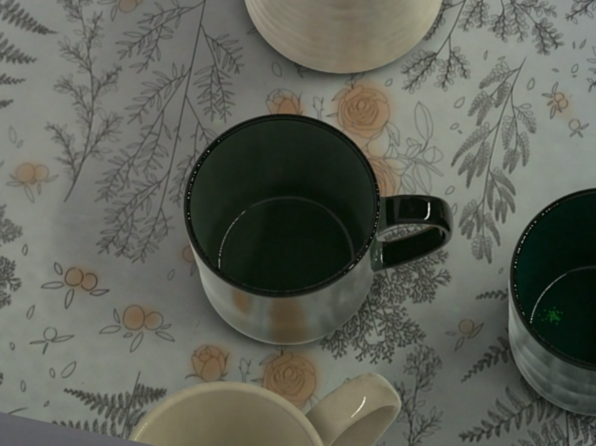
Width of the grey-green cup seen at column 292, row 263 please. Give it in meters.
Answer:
About 0.10 m, judging by the image.
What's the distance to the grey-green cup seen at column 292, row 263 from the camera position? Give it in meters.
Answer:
The camera is 1.42 m from the grey-green cup seen at column 292, row 263.
